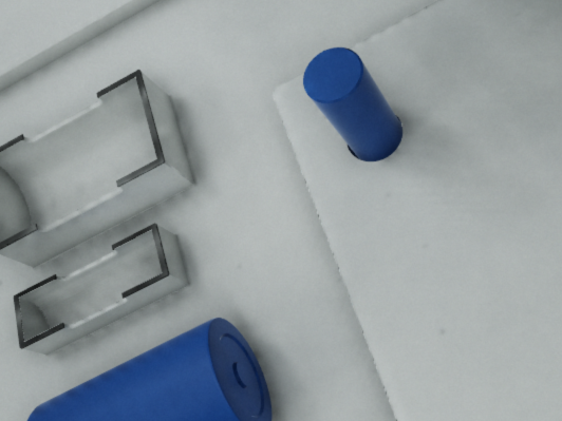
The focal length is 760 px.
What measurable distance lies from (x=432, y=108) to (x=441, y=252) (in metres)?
0.04

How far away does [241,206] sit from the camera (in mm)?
244

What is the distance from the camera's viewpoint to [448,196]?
0.20m

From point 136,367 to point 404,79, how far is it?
109mm

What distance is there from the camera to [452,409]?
18.5 cm

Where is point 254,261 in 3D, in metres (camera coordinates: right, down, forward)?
(-0.008, 0.015, 0.236)

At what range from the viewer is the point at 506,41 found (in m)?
0.21

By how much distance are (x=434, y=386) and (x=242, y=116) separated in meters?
0.11

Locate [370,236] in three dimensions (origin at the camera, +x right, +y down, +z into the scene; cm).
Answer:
(2.4, 0.7, 20.8)

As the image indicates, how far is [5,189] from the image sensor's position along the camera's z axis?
27.0 cm

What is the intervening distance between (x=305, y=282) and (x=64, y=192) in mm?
101

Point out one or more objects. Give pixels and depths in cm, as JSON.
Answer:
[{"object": "large blue cylinder", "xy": [158, 388], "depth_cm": 19.6}]

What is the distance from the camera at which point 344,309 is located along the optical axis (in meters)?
0.22

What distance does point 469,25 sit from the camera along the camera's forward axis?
216 mm

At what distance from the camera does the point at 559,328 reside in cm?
18.1
